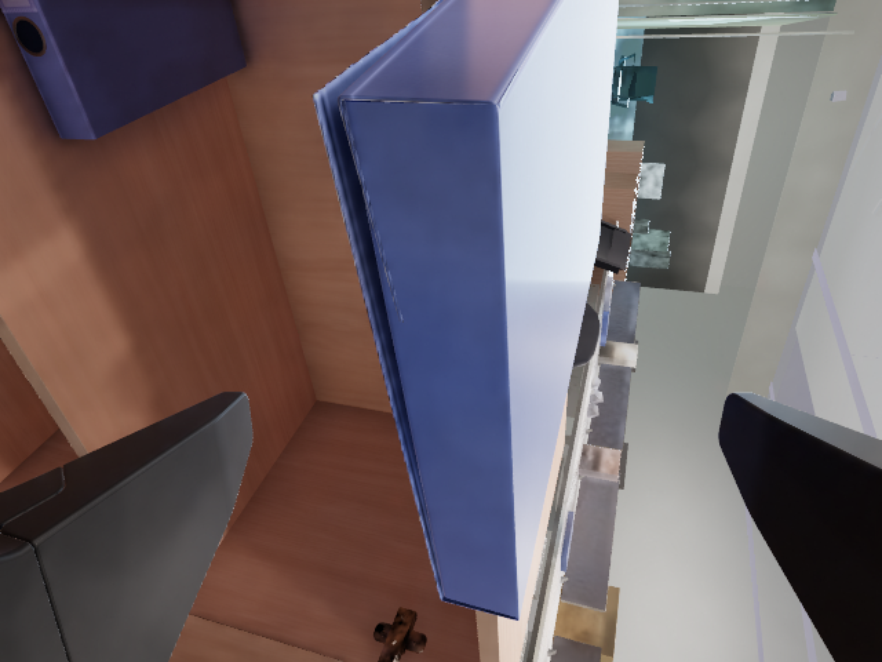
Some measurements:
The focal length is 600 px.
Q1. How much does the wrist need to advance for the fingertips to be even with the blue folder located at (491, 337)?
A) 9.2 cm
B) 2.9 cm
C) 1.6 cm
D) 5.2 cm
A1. D) 5.2 cm

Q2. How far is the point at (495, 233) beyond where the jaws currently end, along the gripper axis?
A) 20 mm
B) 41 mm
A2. B) 41 mm

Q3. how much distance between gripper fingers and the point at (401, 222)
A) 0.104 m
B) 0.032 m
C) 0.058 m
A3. C) 0.058 m

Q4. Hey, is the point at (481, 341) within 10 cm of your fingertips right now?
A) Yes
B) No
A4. A) Yes

